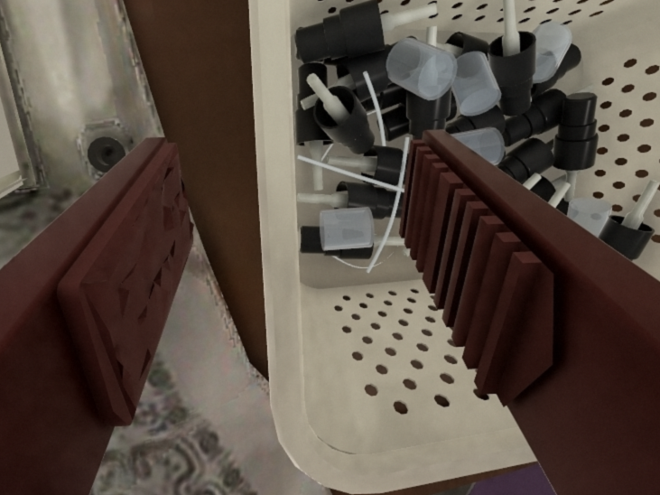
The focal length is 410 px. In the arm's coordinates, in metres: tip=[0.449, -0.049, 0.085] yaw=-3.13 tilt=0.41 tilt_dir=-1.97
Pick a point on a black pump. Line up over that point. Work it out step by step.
Black pump: pixel (368, 24)
Where the gripper would land: (286, 187)
Error right in the picture ≈ 0.041 m
Error up in the picture ≈ 0.054 m
Picture right, in the arm's axes = (cos(yaw), sin(yaw)) = (cos(-3.13), sin(-3.13)) = (-1.000, -0.012)
Picture up, in the arm's axes = (-sin(yaw), cos(yaw)) = (0.012, -1.000)
Move = error right × picture right + error up × picture up = 0.041 × (-1.000, -0.012) + 0.054 × (0.012, -1.000) = (-0.040, -0.054) m
Goal = tip + move = (0.449, -0.049) + (-0.040, -0.054) = (0.409, -0.103) m
Distance to move = √((-0.040)² + (-0.054)²) = 0.067 m
Lined up before the move (within 0.02 m)? 0.067 ≥ 0.02, so no
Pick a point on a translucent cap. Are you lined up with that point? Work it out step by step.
Translucent cap: pixel (471, 70)
Where the gripper would land: (286, 187)
Error right in the picture ≈ 0.090 m
Error up in the picture ≈ 0.042 m
Picture right, in the arm's axes = (cos(yaw), sin(yaw)) = (cos(-3.13), sin(-3.13)) = (-1.000, -0.012)
Picture up, in the arm's axes = (-sin(yaw), cos(yaw)) = (0.012, -1.000)
Move = error right × picture right + error up × picture up = 0.090 × (-1.000, -0.012) + 0.042 × (0.012, -1.000) = (-0.089, -0.043) m
Goal = tip + move = (0.449, -0.049) + (-0.089, -0.043) = (0.360, -0.092) m
Distance to move = √((-0.089)² + (-0.043)²) = 0.099 m
Lined up (within 0.02 m)? 0.099 ≥ 0.02, so no
